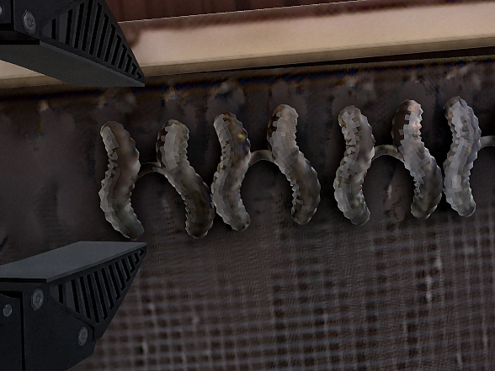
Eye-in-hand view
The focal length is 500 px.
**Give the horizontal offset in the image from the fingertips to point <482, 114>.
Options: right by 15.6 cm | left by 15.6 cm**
right by 15.6 cm

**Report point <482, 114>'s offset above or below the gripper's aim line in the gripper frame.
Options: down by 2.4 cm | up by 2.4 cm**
up by 2.4 cm

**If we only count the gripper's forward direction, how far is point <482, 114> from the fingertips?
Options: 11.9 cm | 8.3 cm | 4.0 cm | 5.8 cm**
4.0 cm

